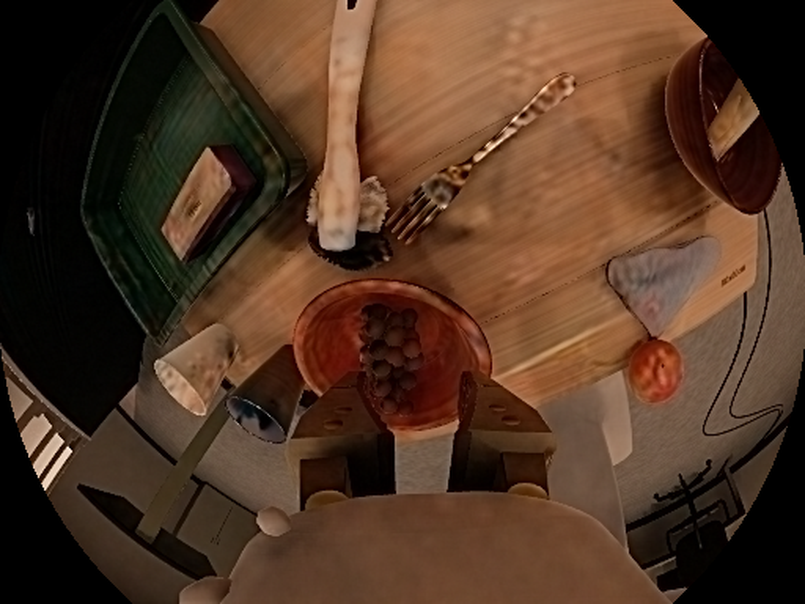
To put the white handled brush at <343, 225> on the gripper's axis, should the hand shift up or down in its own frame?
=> Move up.
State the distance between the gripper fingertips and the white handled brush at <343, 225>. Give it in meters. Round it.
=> Something like 0.12 meters.
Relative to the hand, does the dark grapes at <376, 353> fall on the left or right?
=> For the dark grapes at <376, 353>, it's left.
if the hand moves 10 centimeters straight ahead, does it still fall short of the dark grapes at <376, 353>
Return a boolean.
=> false
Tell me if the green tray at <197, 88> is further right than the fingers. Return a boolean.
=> false
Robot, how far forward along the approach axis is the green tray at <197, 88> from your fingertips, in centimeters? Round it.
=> About 5 centimeters along the axis.
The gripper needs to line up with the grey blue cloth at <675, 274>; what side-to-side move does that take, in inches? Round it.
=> It's 10 inches to the right.
